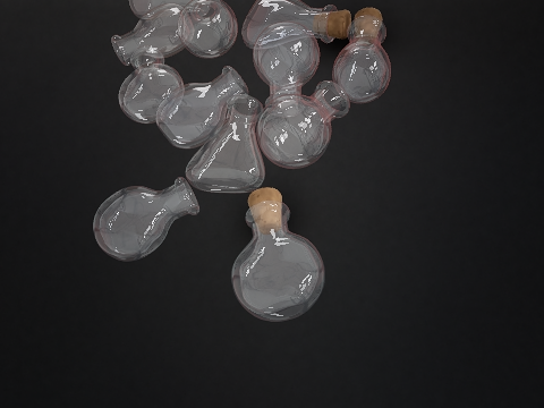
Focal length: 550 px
Assess if the clear bottle at (264, 288) is at a larger distance from the camera than point (426, 50). Yes or no?

no

the depth at the round glass bottle at (294, 138) (millimetres)?

126 millimeters

Looking at this photo, is point (377, 385) or the flask bottle at (230, 166) farther from where the picture was taken?

the flask bottle at (230, 166)

How far from the camera would you say point (124, 308) is (millimetres)?

131 millimeters

Give me the depth of point (317, 223). (Unit: millimetres)

129 millimeters

Tell me how far into the scene point (91, 258) sits, measured from the camera. (Unit: millimetres)

143 millimeters

Judging from the image, how far is the flask bottle at (230, 166) from the clear bottle at (264, 288) (millimetres)?

34 millimeters

